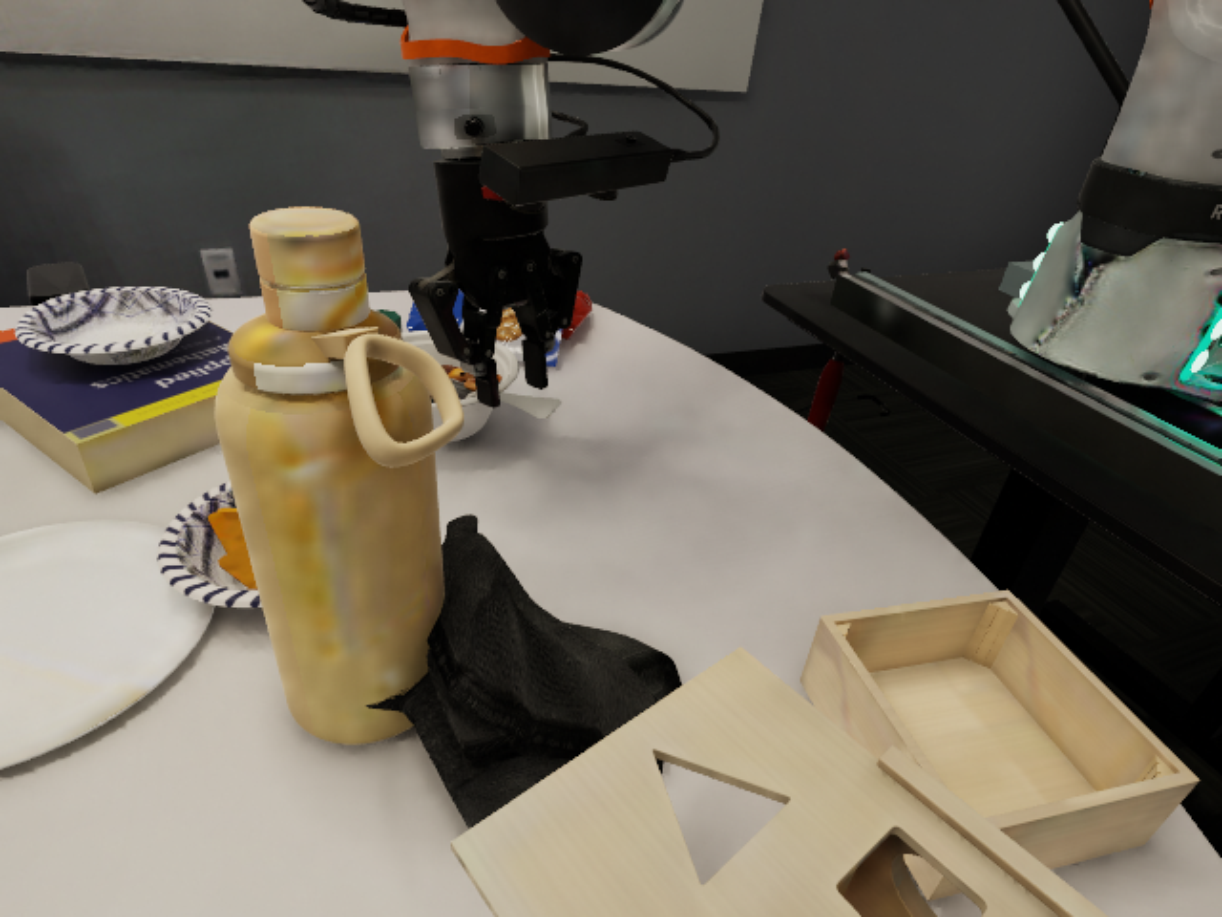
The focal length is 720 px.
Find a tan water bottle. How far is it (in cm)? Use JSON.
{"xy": [296, 463], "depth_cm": 28.7}
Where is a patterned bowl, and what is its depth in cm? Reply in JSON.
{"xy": [75, 325], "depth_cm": 65.2}
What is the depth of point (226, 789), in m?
0.36
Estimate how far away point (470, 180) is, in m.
0.46
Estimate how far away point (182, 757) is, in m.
0.38
